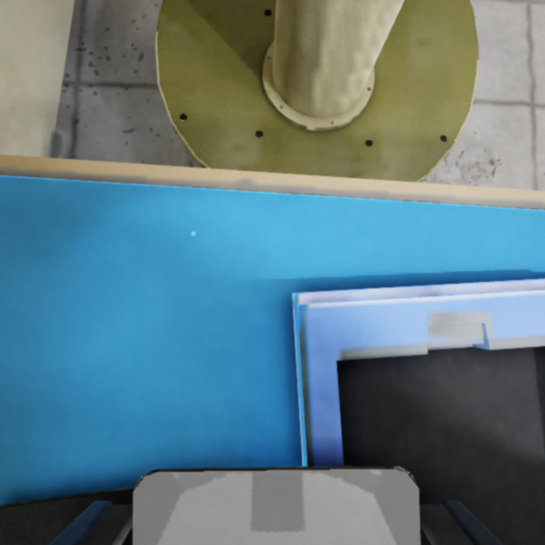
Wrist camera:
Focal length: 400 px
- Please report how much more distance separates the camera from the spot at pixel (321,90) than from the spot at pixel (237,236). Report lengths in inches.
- 17.1 inches
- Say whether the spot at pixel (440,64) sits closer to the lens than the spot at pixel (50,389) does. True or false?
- False
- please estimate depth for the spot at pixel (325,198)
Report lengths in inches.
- 5.9 inches
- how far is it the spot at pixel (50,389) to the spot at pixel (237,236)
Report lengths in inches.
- 3.3 inches
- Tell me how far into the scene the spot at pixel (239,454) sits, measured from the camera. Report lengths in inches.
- 5.6 inches
